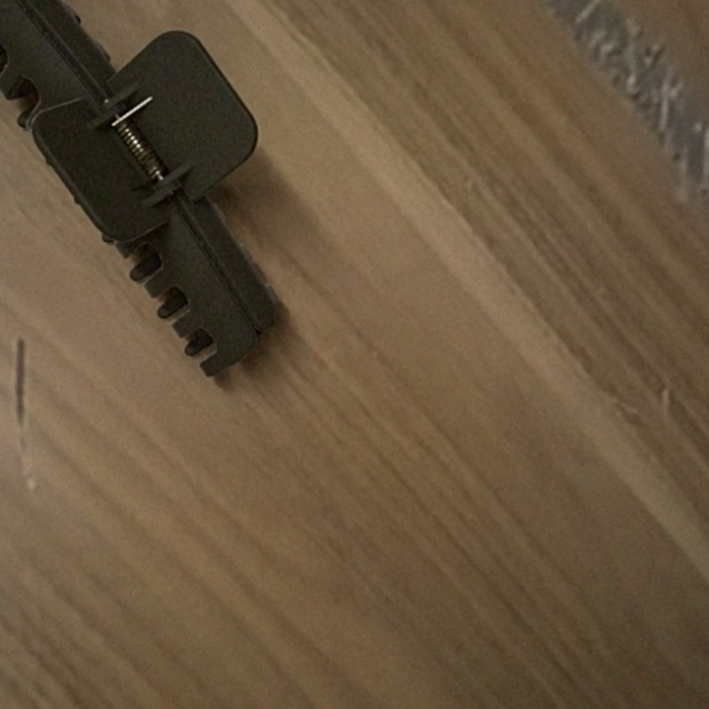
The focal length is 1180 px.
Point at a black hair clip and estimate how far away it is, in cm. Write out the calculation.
Pixel: (160, 150)
Edge pixels: (79, 204), (235, 90)
Size in pixels = √((235 - 79)² + (204 - 90)²) = 193 px
Real size ≈ 4.4 cm
Distance = focal length · real size / size in pixels = 1180 · 4.4 / 193 = 26.9 cm
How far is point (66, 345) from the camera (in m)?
0.304
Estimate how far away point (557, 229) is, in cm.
34.2
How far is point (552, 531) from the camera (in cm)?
33.3
